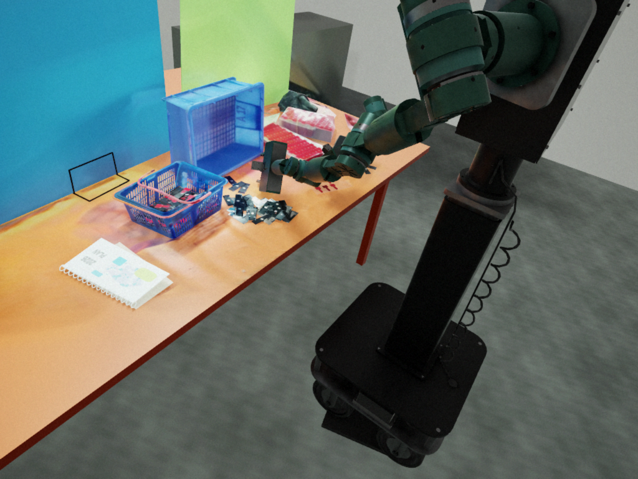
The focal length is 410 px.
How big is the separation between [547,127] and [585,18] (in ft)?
0.664

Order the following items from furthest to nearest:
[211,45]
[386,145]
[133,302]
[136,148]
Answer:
[211,45], [136,148], [133,302], [386,145]

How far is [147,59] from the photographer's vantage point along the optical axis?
1202 mm

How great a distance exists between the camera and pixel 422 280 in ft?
3.692

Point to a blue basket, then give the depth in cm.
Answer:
(129,204), 101.9 cm

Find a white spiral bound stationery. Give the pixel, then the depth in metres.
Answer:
[117, 266], 0.947 metres

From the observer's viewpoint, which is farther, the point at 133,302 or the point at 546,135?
the point at 133,302

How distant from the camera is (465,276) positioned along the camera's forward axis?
3.415ft

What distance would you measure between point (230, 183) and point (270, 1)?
2.697ft

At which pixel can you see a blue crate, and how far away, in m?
(229, 108), 1.435 m

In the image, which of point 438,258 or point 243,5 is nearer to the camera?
point 438,258

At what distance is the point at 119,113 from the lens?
1.195m

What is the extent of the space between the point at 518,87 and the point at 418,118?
193 mm

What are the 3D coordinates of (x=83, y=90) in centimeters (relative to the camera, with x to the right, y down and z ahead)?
(-61.6, -38.8, 106.8)

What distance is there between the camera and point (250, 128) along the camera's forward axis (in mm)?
1465

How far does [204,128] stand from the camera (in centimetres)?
137.1

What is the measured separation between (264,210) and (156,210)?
12.79 inches

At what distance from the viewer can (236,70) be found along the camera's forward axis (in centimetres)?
166.0

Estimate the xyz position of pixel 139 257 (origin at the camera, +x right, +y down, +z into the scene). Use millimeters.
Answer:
(-441, 45, 1007)

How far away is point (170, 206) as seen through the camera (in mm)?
1154
